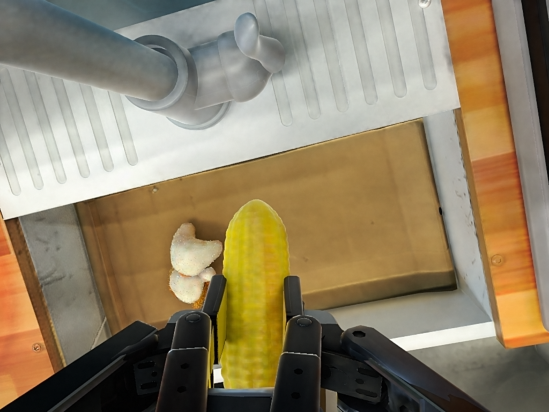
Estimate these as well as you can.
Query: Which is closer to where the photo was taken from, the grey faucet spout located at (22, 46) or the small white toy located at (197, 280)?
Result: The grey faucet spout.
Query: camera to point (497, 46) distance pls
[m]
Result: 0.245 m.
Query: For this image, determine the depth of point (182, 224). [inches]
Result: I'd estimate 14.7 in.
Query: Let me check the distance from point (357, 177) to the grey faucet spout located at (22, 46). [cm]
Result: Estimated: 28.9 cm.
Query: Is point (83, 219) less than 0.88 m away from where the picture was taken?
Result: yes
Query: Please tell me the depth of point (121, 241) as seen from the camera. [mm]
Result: It's 393 mm away.
